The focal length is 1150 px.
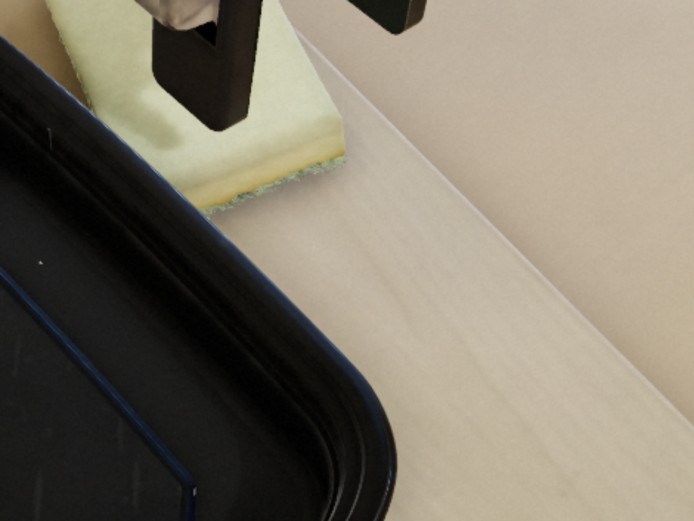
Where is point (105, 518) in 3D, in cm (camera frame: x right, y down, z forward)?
(-6.3, 6.7, 29.7)

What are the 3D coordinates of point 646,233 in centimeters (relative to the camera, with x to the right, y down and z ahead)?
(9.7, -0.9, 37.7)

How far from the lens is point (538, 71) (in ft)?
1.351

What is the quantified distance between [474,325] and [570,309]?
27mm

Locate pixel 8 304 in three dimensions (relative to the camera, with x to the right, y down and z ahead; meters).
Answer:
(-0.098, 0.013, 0.331)

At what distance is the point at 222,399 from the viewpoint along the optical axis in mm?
314

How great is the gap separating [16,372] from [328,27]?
7.16 inches

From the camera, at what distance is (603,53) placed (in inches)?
16.29

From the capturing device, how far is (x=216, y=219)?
345 millimetres

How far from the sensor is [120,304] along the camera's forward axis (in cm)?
33.1

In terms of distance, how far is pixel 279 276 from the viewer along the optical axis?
1.096 ft

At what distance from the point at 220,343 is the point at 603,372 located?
0.103 metres

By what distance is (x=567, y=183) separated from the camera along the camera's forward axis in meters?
0.388

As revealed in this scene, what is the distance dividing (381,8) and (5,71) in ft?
0.447

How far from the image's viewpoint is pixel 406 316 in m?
0.325

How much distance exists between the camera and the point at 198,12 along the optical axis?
19.0 cm

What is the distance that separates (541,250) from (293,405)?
0.125 metres
